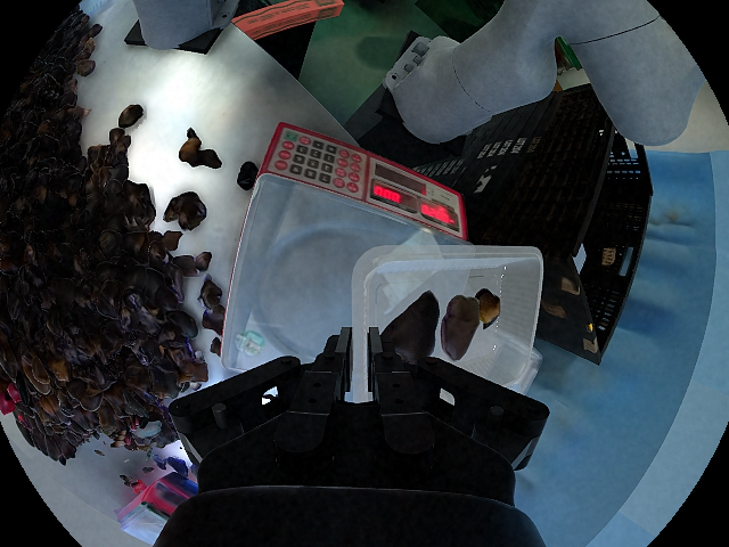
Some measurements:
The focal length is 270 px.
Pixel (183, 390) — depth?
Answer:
33.9 centimetres
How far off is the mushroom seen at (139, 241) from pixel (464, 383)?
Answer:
40.0 centimetres
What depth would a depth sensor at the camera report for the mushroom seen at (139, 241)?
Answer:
27.8 centimetres
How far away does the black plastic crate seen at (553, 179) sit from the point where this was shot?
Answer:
38.3 centimetres
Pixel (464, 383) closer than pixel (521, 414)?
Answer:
no
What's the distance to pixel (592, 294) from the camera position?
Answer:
53.3 centimetres
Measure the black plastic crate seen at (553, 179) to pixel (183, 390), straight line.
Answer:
72.1 centimetres
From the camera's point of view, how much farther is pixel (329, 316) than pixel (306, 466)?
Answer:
25.0 centimetres
